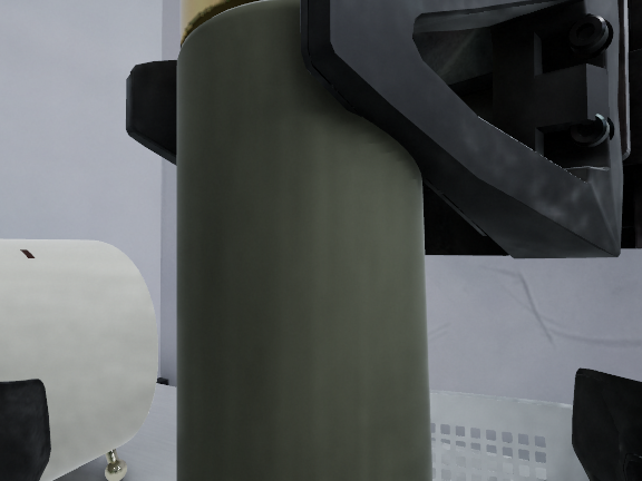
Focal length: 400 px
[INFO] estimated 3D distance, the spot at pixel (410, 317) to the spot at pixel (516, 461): 15.2 in
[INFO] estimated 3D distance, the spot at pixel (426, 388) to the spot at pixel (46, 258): 15.8 in
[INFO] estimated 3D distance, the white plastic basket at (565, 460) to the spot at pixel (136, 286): 17.0 in
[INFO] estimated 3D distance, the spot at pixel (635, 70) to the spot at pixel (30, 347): 15.3 in
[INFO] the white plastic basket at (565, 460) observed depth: 13.8 in
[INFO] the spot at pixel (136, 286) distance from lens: 16.3 in
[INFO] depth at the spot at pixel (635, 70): 3.6 in
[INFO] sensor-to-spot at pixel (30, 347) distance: 12.1 in
